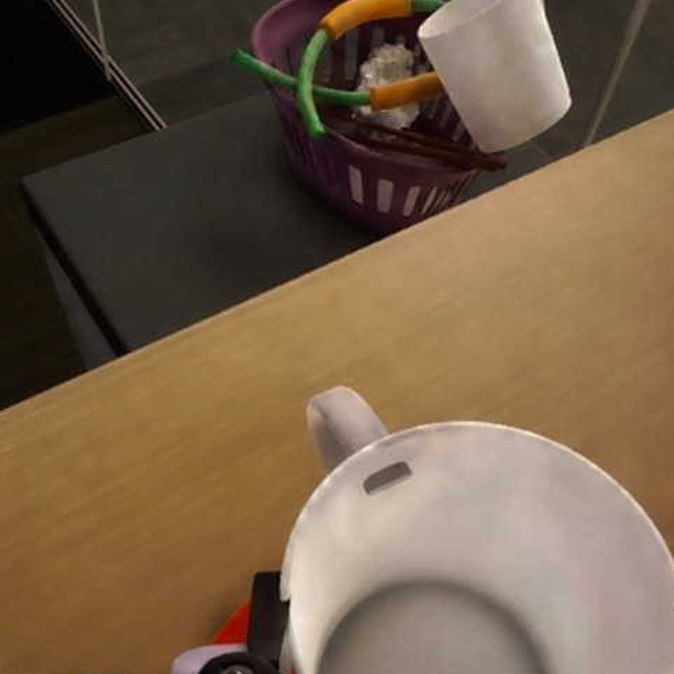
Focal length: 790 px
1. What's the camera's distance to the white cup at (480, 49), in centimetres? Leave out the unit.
48.5
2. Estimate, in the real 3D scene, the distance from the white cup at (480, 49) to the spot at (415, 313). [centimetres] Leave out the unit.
22.1
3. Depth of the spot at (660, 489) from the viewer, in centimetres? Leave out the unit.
29.5
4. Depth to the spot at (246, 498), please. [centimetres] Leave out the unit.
27.8
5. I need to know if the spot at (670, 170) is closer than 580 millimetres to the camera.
Yes.
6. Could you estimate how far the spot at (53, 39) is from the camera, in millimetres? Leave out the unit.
1721
